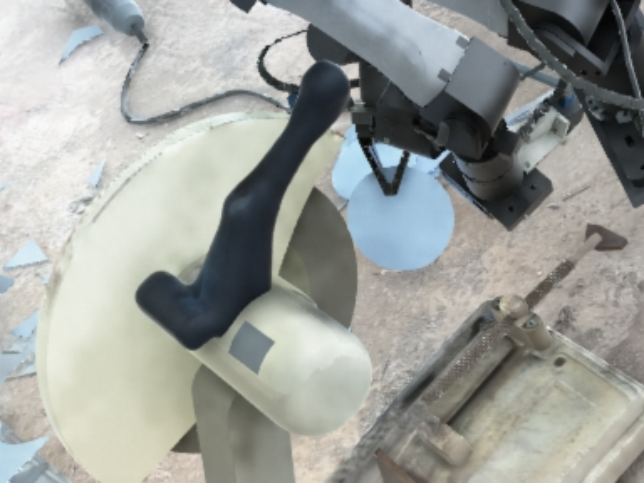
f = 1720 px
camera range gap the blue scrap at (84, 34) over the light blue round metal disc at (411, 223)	0.71 m
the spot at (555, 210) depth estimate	1.88 m
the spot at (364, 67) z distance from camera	1.82 m
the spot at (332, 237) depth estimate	1.59 m
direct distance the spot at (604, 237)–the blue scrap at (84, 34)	1.13 m
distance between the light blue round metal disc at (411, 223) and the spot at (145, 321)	0.46 m
